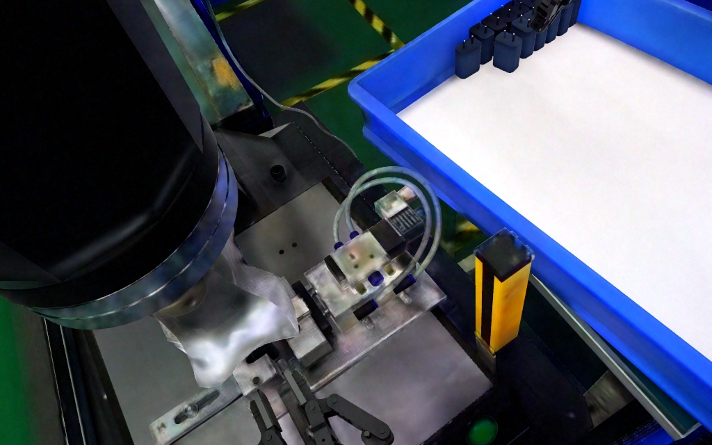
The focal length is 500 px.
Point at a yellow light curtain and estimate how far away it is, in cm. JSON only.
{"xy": [502, 297], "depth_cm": 38.7}
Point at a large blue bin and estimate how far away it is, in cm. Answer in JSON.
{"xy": [619, 329], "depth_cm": 50.0}
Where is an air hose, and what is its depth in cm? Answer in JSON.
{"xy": [405, 273], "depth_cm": 52.5}
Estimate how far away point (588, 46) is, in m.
0.755
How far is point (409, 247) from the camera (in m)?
0.726
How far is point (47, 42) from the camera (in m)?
0.165
